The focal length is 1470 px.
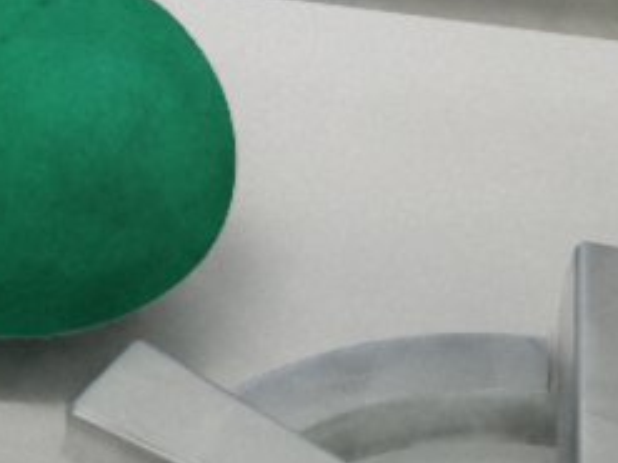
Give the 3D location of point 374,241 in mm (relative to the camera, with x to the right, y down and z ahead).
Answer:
(11, 2, 257)

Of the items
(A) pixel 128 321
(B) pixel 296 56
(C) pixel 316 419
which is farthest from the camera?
(B) pixel 296 56

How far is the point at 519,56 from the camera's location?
311 millimetres

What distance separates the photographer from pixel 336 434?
207 millimetres

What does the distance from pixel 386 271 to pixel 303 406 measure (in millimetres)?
50

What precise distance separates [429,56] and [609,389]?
4.94 inches

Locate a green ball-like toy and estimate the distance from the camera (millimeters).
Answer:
(66, 113), 187 millimeters

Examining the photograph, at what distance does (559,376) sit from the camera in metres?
0.207

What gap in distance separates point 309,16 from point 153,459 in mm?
157

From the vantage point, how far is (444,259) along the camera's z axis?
0.255m

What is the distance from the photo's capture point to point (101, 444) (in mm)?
180

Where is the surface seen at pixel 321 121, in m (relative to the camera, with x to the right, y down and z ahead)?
(0.002, -0.021, 0.284)

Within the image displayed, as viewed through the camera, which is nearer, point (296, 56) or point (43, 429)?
point (43, 429)

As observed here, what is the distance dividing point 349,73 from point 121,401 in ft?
0.433

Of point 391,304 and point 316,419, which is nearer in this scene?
point 316,419

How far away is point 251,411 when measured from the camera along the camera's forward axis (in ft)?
0.605

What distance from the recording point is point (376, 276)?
249mm

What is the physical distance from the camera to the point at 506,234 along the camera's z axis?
10.35 inches
